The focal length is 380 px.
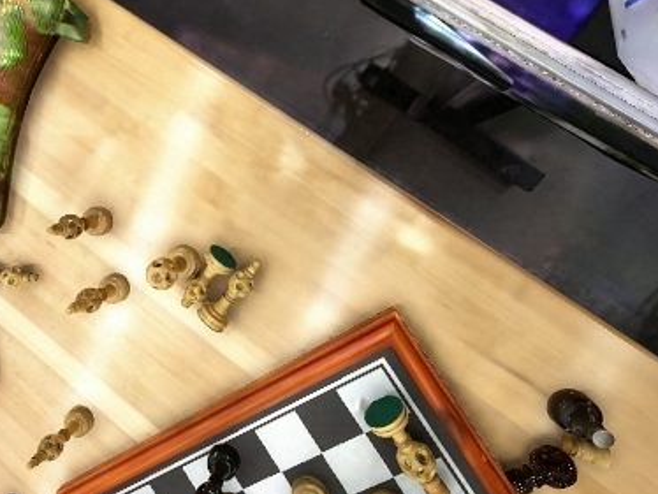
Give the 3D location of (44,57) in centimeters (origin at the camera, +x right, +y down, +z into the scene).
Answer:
(-25.9, -17.5, 27.6)

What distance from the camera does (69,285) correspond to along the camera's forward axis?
0.324 metres

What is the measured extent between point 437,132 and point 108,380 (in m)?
1.154

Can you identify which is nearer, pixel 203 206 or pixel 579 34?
pixel 203 206

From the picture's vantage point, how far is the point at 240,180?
1.019ft

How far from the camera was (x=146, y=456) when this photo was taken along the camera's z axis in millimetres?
334

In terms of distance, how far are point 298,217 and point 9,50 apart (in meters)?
0.296

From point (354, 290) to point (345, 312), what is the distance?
19mm

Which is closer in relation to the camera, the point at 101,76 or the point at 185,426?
the point at 101,76

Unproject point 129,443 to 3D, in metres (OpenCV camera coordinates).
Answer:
(-0.199, 0.191, 0.352)

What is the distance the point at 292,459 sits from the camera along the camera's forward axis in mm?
332

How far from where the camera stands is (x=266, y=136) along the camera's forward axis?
12.00 inches

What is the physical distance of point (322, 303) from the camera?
0.330 metres

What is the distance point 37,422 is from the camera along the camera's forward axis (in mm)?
349

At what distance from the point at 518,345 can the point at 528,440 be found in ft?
0.245

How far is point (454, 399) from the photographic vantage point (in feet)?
1.081

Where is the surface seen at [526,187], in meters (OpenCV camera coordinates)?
(0.545, -0.193, 1.264)

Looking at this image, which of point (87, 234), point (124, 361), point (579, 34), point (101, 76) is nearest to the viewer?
point (101, 76)

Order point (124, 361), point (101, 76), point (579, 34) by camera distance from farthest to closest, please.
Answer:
point (579, 34) → point (124, 361) → point (101, 76)

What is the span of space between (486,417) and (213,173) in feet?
0.962

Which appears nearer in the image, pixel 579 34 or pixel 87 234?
pixel 87 234

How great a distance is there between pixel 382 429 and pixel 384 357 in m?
0.049

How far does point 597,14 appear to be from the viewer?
39.1 cm
